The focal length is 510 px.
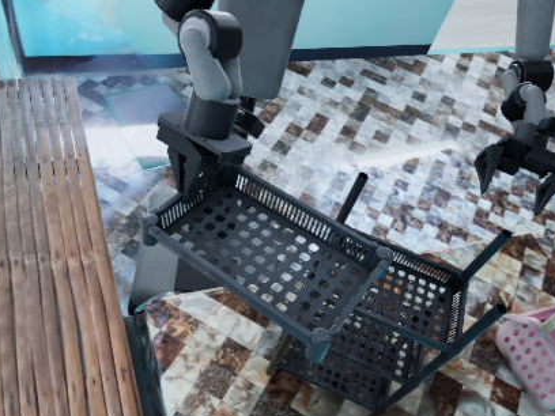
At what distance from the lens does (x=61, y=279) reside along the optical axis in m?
1.133

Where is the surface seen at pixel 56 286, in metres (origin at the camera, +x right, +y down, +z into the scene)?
(-0.503, 0.178, 1.120)

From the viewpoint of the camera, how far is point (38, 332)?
1.043m

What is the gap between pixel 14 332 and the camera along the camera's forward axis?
3.388ft

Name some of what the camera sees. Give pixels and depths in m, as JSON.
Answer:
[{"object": "black plastic crate", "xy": [376, 269], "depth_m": 0.591}]

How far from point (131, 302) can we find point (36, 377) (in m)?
0.663

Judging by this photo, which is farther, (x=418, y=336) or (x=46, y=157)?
(x=46, y=157)

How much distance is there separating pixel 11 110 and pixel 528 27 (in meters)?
1.301

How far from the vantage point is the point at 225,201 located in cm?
67.8

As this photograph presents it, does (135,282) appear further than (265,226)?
Yes

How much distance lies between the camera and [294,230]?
2.169 ft

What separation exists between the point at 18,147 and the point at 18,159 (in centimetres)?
4.6

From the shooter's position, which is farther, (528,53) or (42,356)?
(42,356)

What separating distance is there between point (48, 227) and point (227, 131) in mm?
814

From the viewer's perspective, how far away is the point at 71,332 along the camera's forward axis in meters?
1.060

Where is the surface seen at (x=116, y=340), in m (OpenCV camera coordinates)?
(-0.350, 0.288, 1.071)

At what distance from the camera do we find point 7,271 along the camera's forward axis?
43.91 inches

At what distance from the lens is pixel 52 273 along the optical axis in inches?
44.78
